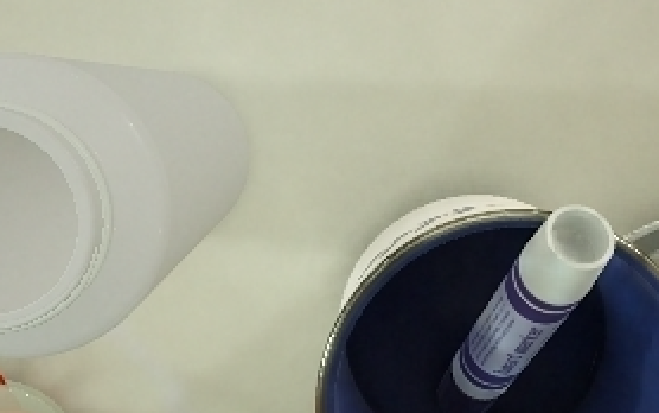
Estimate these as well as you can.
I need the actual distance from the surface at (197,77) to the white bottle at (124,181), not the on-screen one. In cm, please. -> 15.5 centimetres
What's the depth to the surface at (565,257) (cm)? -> 22.2 centimetres
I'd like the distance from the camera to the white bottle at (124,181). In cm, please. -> 17.6 centimetres
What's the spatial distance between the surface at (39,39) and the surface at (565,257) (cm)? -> 18.7 centimetres
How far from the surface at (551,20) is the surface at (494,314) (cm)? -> 11.0 centimetres
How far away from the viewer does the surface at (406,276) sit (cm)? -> 33.0 centimetres
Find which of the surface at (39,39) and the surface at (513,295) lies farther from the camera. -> the surface at (39,39)
